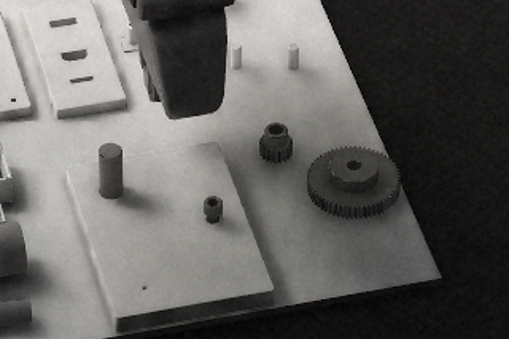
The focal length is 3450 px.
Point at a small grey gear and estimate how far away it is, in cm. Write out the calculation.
Position in the image: (272, 151)
Opposite edges: (275, 122), (275, 163)
Size in the image = 163 - 122 = 41 px
Actual size ≈ 2.8 cm
Depth = focal length * actual size / size in the image = 3450 * 2.8 / 41 = 235.6 cm
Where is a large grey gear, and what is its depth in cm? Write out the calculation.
Position in the image: (345, 191)
Opposite edges: (307, 183), (400, 183)
Size in the image = 400 - 307 = 93 px
Actual size ≈ 6.2 cm
Depth = focal length * actual size / size in the image = 3450 * 6.2 / 93 = 230.0 cm
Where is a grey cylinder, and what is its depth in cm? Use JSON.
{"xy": [110, 159], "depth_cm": 226.4}
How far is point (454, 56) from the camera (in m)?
2.429
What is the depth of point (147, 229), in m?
2.262
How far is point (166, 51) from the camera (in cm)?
218.4
